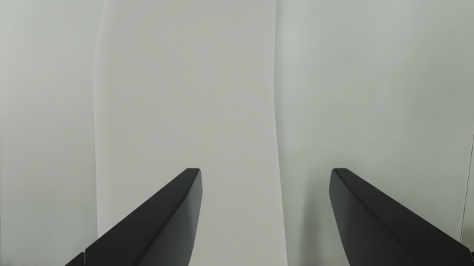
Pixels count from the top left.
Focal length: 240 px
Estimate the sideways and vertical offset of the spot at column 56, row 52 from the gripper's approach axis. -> left 0.086 m, up 0.035 m
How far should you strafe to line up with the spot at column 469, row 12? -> right 0.088 m
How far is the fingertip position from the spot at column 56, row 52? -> about 0.100 m
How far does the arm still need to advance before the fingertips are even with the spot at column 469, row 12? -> about 0.045 m
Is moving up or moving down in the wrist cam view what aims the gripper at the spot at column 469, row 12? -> up
